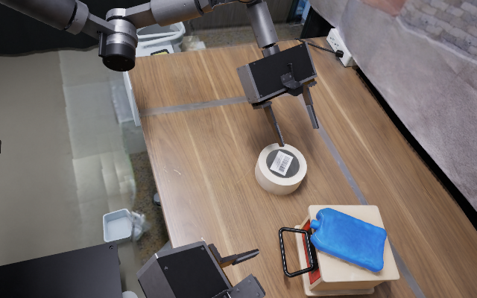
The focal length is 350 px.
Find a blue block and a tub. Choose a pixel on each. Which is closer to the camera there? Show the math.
Blue block: at (351, 239), depth ≈ 64.9 cm
Tub: at (118, 230), depth ≈ 160.6 cm
Compare the depths: 64.9 < 160.6
Closer to the camera: blue block
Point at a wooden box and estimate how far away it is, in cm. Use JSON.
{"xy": [348, 279], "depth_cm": 63.3}
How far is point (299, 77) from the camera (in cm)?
73.8
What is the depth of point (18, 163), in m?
1.726
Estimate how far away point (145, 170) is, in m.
1.804
